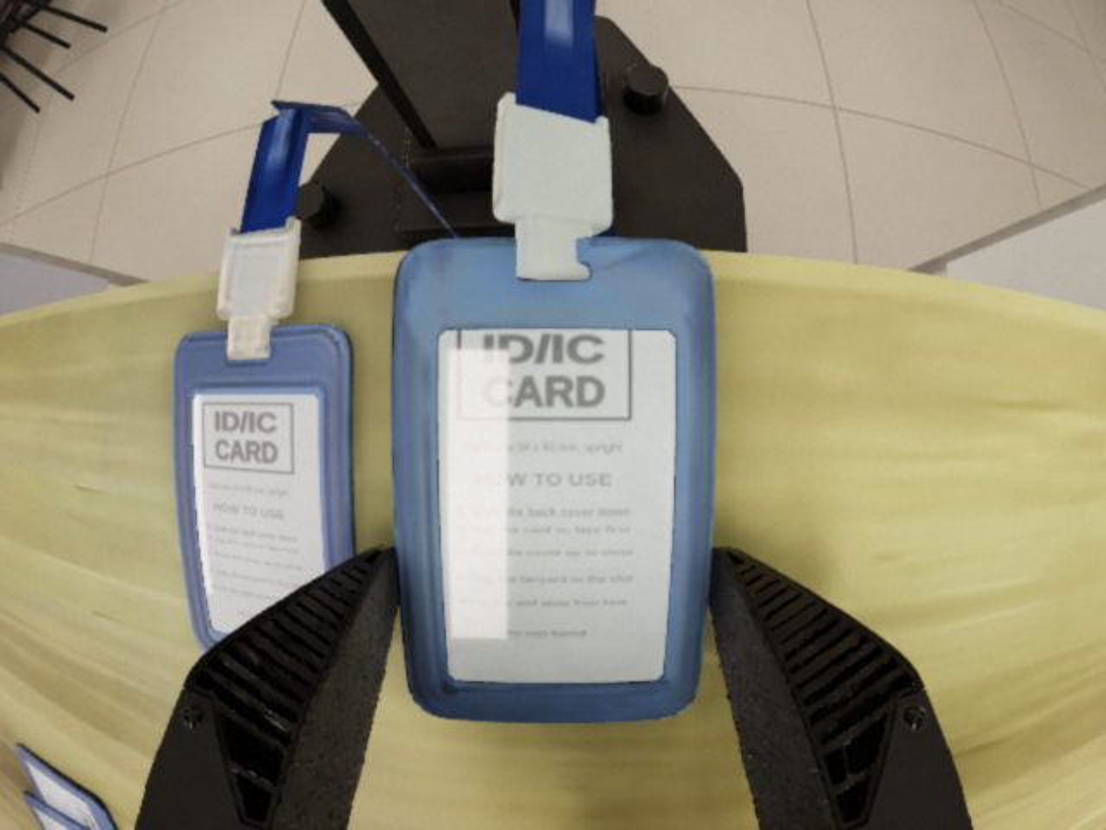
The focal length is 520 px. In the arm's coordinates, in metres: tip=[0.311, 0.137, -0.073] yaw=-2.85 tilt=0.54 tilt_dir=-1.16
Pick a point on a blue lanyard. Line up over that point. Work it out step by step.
Blue lanyard: at (553, 71)
Spot straight below the gripper: (557, 520)
Offset right in the image ~ 0.001 m
Offset up in the image ~ 0.108 m
Image right, in the arm's axes = (cos(yaw), sin(yaw)) = (cos(-2.85), sin(-2.85)) = (-0.958, -0.287)
Image up, in the arm's axes = (-sin(yaw), cos(yaw)) = (0.287, -0.958)
Move = offset right * image right + offset up * image up = 0.001 * (-0.958, -0.287) + 0.108 * (0.287, -0.958) = (0.030, -0.104) m
Goal = tip + move = (0.311, 0.137) + (0.030, -0.104) = (0.341, 0.033) m
Distance to move = sqrt(0.030**2 + (-0.104)**2) = 0.108 m
Already lined up (within 0.02 m)? 0.108 >= 0.02, so no
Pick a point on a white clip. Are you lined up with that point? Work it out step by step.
White clip: at (552, 165)
Spot straight below the gripper: (557, 520)
Offset right in the image ~ 0.001 m
Offset up in the image ~ 0.081 m
Image right, in the arm's axes = (cos(yaw), sin(yaw)) = (cos(-2.85), sin(-2.85)) = (-0.958, -0.287)
Image up, in the arm's axes = (-sin(yaw), cos(yaw)) = (0.287, -0.958)
Move = offset right * image right + offset up * image up = 0.001 * (-0.958, -0.287) + 0.081 * (0.287, -0.958) = (0.022, -0.078) m
Goal = tip + move = (0.311, 0.137) + (0.022, -0.078) = (0.333, 0.059) m
Distance to move = sqrt(0.022**2 + (-0.078)**2) = 0.081 m
Lined up (within 0.02 m)? 0.081 >= 0.02, so no
